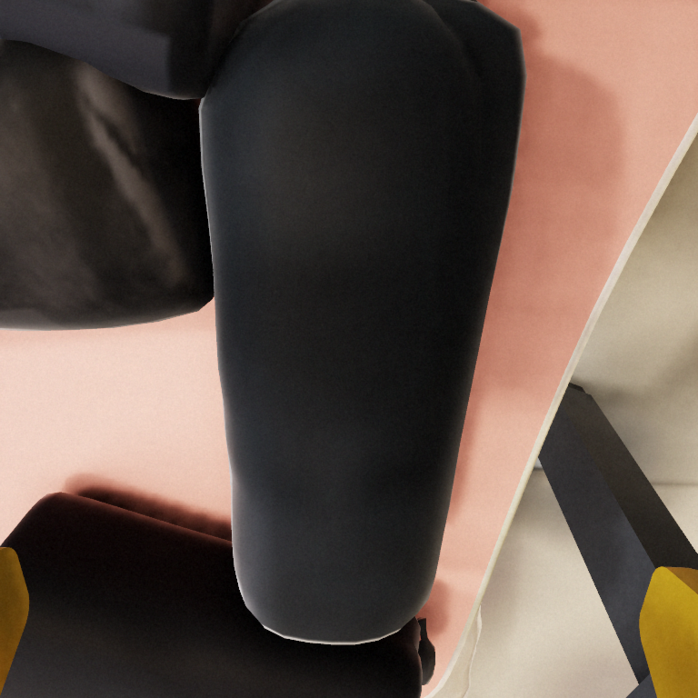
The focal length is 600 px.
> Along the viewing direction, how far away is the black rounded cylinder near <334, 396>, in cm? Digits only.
13.7
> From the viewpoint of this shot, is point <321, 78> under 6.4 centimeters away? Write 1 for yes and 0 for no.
0
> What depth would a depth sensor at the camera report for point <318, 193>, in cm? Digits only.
11.6
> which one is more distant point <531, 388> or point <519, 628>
point <519, 628>
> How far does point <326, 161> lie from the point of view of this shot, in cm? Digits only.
11.4
